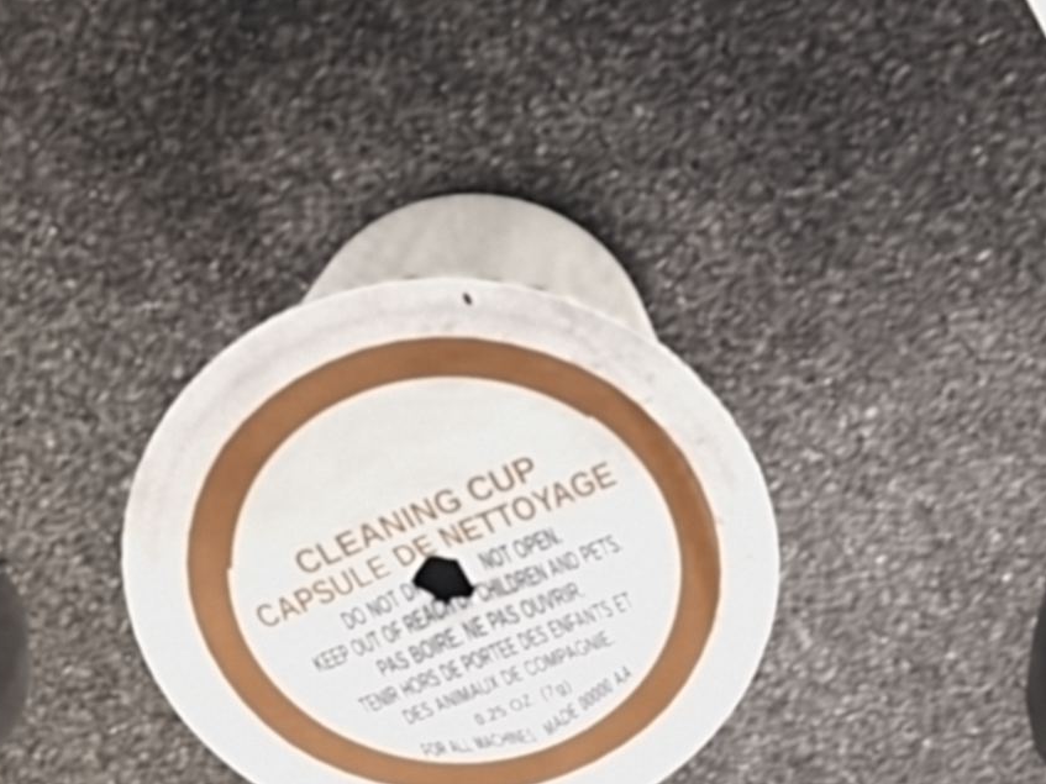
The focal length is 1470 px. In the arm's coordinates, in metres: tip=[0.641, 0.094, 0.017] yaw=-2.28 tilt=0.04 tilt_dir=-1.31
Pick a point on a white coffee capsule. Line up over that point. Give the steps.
White coffee capsule: at (392, 608)
Where the gripper would land: (528, 524)
Error right in the picture ≈ -0.011 m
Error up in the picture ≈ -0.008 m
Picture right, in the arm's axes = (cos(yaw), sin(yaw)) = (cos(-2.28), sin(-2.28)) = (-0.651, -0.759)
Picture up, in the arm's axes = (-sin(yaw), cos(yaw)) = (0.759, -0.651)
Move = error right × picture right + error up × picture up = -0.011 × (-0.651, -0.759) + (-0.008) × (0.759, -0.651) = (0.001, 0.014) m
New position = tip + move = (0.641, 0.094) + (0.001, 0.014) = (0.642, 0.108) m
Length of the move = √(0.001² + 0.014²) = 0.014 m
Already lined up (within 0.02 m)? 0.014 < 0.02, so yes
